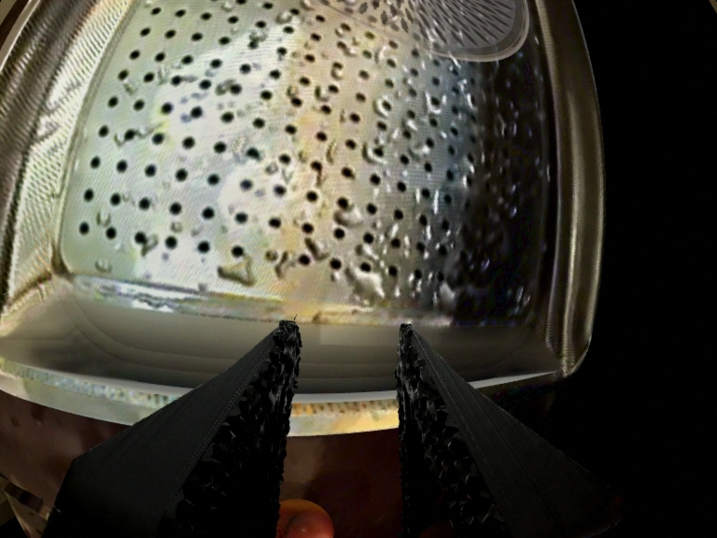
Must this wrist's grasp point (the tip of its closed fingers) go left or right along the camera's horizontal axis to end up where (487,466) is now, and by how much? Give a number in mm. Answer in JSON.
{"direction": "right", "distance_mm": 22}

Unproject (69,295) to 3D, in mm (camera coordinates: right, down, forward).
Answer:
(-138, 13, 101)

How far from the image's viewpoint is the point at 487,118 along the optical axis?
0.18 m

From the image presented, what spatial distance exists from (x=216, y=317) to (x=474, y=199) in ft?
0.53

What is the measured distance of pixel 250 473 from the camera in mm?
65

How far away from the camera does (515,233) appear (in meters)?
0.20

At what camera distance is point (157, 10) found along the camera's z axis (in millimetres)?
100

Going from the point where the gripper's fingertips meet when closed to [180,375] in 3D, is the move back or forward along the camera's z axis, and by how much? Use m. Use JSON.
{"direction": "forward", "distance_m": 0.022}

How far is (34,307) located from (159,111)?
109mm

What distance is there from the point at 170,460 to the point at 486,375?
19.7cm

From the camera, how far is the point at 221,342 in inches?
5.21

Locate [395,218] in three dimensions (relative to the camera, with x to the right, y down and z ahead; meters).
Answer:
(0.020, -0.027, 0.161)

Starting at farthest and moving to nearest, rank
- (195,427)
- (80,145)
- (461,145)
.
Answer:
(461,145)
(80,145)
(195,427)

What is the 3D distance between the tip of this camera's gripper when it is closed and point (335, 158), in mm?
91

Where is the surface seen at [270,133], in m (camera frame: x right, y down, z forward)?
(-0.042, -0.065, 0.133)

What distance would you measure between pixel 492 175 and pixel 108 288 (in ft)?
0.75

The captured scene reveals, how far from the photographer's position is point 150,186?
0.376ft

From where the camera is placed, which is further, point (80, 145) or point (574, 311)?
point (574, 311)

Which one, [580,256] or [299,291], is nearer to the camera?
[299,291]

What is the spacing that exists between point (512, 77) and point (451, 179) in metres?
0.12

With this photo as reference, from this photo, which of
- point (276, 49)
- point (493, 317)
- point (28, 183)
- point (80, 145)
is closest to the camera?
point (28, 183)

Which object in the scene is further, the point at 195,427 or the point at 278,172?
the point at 278,172

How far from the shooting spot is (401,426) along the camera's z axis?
0.08m

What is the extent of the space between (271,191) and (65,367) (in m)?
0.13

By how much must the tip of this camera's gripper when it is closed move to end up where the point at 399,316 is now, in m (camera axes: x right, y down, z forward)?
(0.026, 0.003, 0.067)

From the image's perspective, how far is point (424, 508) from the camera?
0.210 ft

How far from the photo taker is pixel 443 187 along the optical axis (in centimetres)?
17.1
